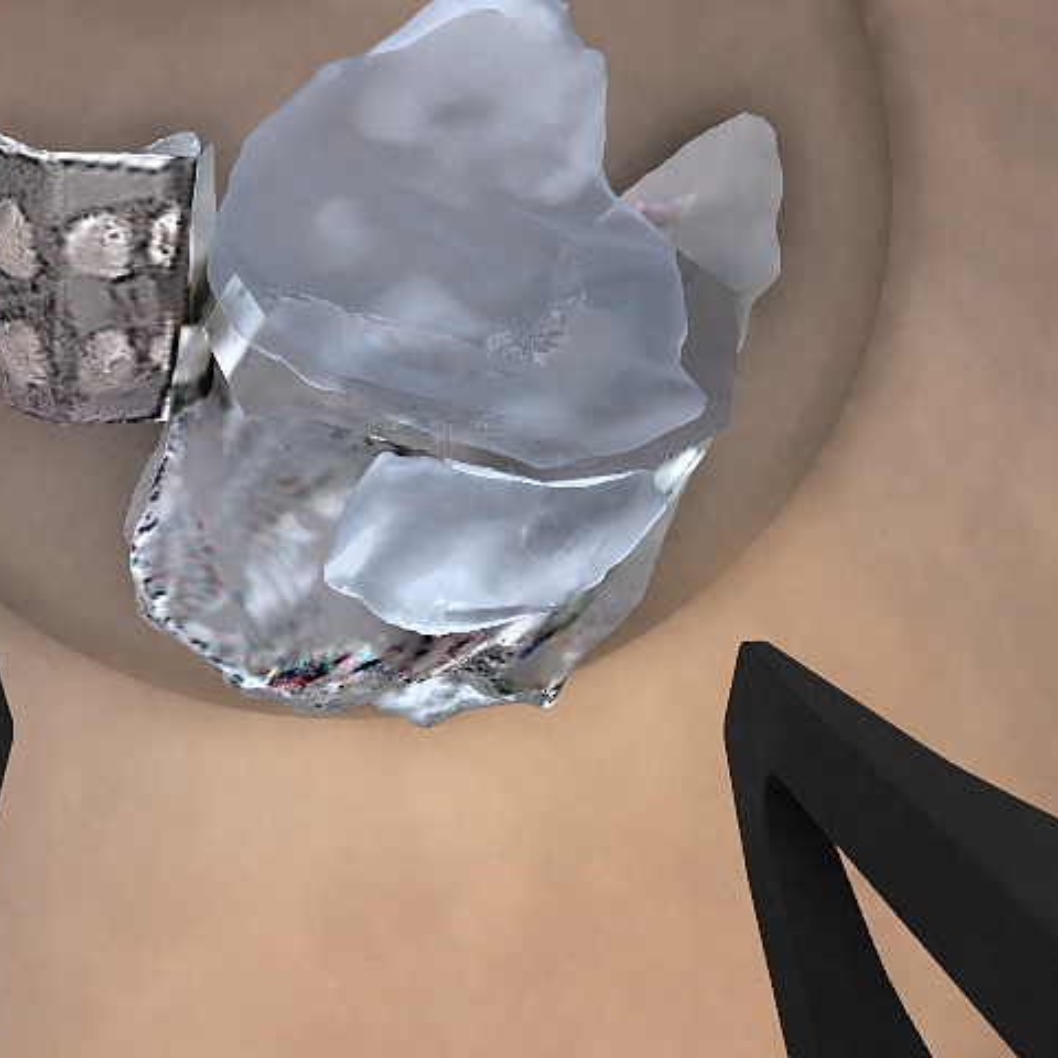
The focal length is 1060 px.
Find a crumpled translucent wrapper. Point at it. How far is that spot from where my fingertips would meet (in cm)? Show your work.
Where the fingertips would meet: pixel (367, 683), depth: about 12.1 cm
Crumpled translucent wrapper: pixel (479, 223), depth: about 15.9 cm
Ahead = object depth - fingertip depth = 15.9 - 12.1 = 3.8 cm
Right of the fingertips: about 1.4 cm
Down from the fingertips: about -6.3 cm
Total distance = sqrt(ahead^2 + right^2 + down^2) = sqrt(3.8^2 + 1.4^2 + (-6.3)^2) = 7.5 cm
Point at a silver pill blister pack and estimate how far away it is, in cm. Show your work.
Location: (73, 320)
Edges: (95, 152), (95, 425)
Apparent size = 425 - 152 = 273 px
Real size: about 4.2 cm
Depth = focal length * real size / apparent size = 1060 * 4.2 / 273 = 16.3 cm
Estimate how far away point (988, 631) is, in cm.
17.6
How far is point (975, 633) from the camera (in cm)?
17.8
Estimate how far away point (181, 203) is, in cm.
15.8
